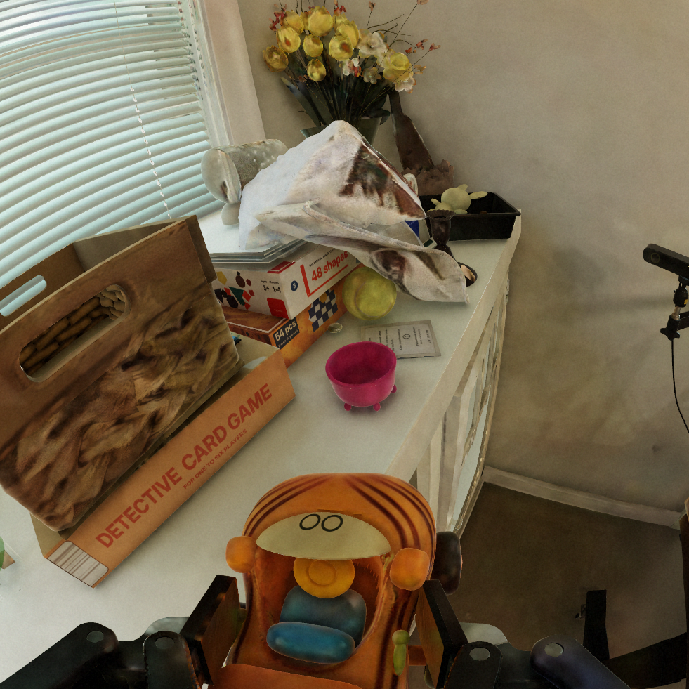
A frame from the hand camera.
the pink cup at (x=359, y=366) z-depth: 318 mm
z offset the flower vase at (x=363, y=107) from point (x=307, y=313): 282 mm
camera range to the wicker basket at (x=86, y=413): 155 mm
